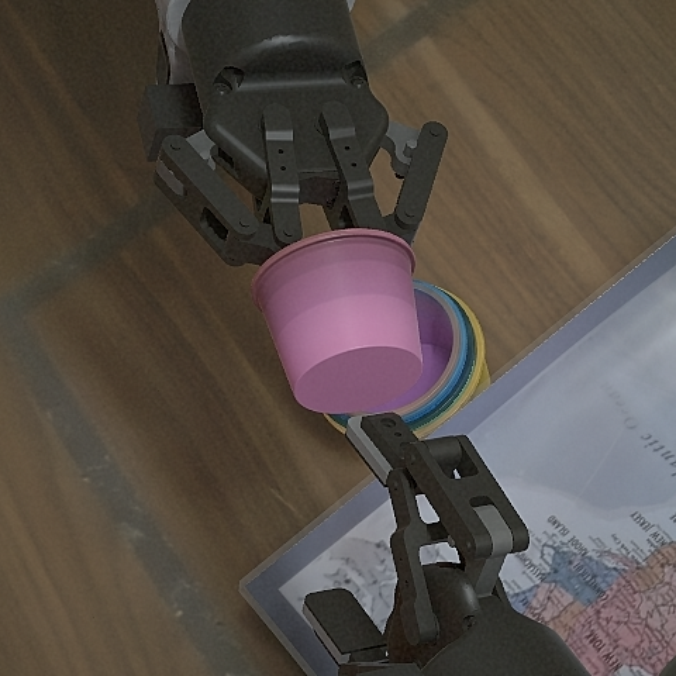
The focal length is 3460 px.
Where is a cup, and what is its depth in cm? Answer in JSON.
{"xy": [335, 316], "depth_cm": 143.5}
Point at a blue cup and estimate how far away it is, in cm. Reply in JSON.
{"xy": [441, 397], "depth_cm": 165.5}
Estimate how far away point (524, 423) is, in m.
1.660
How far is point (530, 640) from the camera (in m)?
1.310
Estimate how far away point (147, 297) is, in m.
1.805
